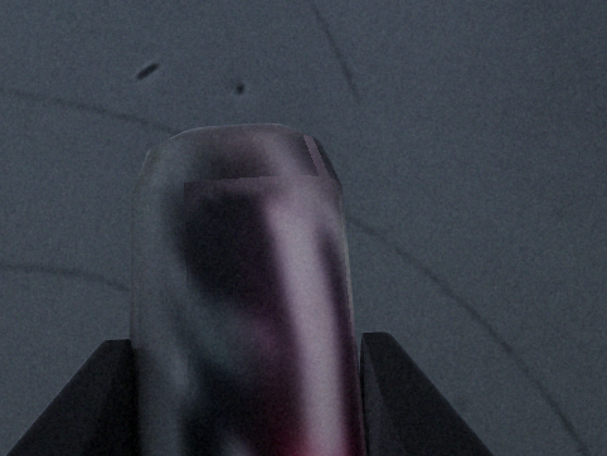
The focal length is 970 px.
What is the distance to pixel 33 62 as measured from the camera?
23.6 centimetres

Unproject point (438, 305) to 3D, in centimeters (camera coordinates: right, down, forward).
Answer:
(3.0, 1.7, 21.7)

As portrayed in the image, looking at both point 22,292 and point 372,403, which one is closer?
point 372,403

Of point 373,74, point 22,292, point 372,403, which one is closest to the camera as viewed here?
point 372,403

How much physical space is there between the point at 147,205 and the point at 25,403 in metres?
0.110

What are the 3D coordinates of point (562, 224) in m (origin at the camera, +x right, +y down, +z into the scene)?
(0.060, -0.001, 0.224)

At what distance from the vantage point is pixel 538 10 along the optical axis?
24.5cm

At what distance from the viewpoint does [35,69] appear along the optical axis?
0.235m

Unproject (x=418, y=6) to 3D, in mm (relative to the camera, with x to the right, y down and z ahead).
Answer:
(29, -56, 245)

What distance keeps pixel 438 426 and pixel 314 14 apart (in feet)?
0.572

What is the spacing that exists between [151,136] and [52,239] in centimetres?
3.4

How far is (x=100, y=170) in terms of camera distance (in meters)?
0.226

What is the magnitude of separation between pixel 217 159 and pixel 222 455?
3.4 cm

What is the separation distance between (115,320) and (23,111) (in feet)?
0.189

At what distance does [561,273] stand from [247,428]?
0.135 metres

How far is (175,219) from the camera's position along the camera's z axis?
110 millimetres

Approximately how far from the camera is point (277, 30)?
0.791 ft

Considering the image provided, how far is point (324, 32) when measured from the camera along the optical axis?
0.241 metres

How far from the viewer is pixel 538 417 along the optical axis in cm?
20.8

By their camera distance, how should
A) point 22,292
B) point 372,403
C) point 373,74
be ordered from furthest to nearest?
1. point 373,74
2. point 22,292
3. point 372,403

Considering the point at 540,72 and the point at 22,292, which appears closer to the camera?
the point at 22,292

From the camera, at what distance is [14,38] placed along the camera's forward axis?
0.238 metres

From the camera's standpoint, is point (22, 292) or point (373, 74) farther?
point (373, 74)
